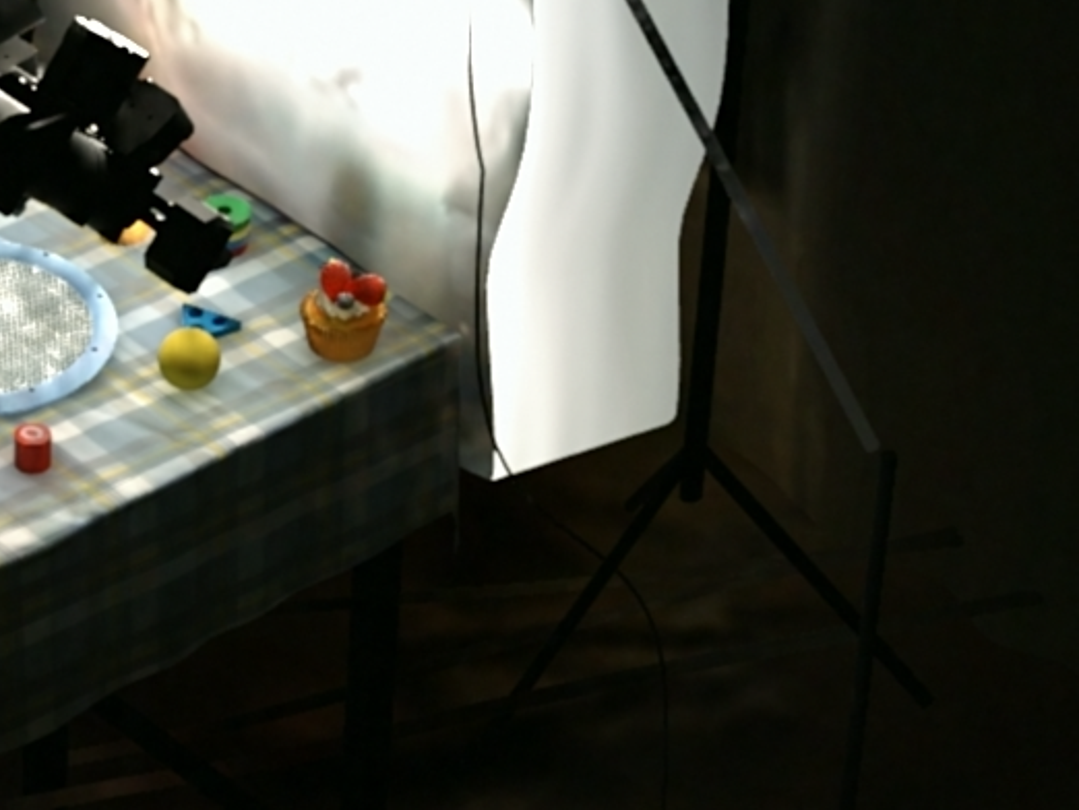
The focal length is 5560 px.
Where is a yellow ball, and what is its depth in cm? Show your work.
Position in the image: (182, 362)
Opposite edges: (157, 359), (221, 359)
Size in pixels = 221 - 157 = 64 px
Physical size ≈ 5.0 cm
Depth = focal length · physical size / size in pixels = 5560 · 5.0 / 64 = 434.4 cm
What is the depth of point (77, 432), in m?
4.31
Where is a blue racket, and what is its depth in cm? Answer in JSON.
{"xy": [54, 265], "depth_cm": 447.5}
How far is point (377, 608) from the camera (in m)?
4.58
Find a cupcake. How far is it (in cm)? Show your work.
Position in the image: (358, 319)
Opposite edges: (324, 359), (358, 270)
Size in pixels = √((358 - 324)² + (359 - 270)²) = 95 px
Physical size ≈ 7.5 cm
Depth = focal length · physical size / size in pixels = 5560 · 7.5 / 95 = 438.9 cm
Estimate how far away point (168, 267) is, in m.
3.95
